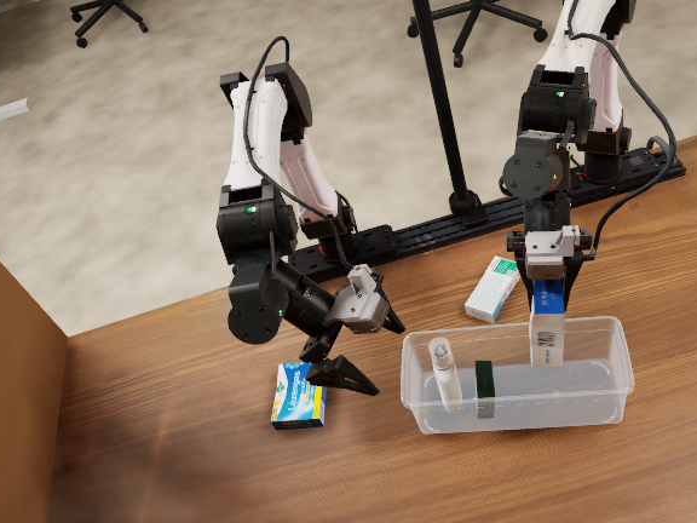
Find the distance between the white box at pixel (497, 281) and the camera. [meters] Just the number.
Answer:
1.173
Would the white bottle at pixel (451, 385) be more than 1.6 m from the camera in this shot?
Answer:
No.
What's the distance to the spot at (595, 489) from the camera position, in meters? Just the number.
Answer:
0.931
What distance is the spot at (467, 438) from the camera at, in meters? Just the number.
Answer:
1.027
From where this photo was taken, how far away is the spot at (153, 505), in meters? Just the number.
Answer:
1.084
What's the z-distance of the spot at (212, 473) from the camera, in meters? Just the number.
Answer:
1.095
